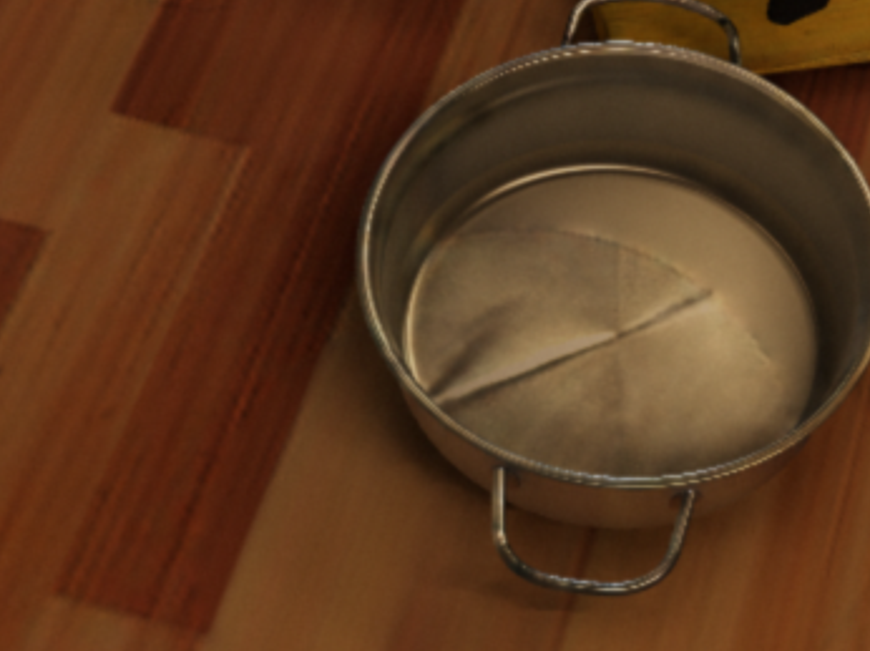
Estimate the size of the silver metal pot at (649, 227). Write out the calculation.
Actual span: about 9.6 cm
Opposite edges: (440, 98), (781, 471)
Apparent span = sqrt((781 - 440)^2 + (471 - 98)^2) = 505 px
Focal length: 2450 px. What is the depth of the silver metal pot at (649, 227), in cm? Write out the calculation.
Distance from the camera = focal length * actual span / apparent span = 2450 * 9.6 / 505 = 46.6 cm
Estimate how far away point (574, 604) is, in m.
0.44
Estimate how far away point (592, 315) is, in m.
0.47
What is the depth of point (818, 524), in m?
0.45
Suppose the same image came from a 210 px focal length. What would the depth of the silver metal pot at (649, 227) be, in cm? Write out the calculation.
Distance from the camera = focal length * actual span / apparent span = 210 * 9.6 / 505 = 4.0 cm
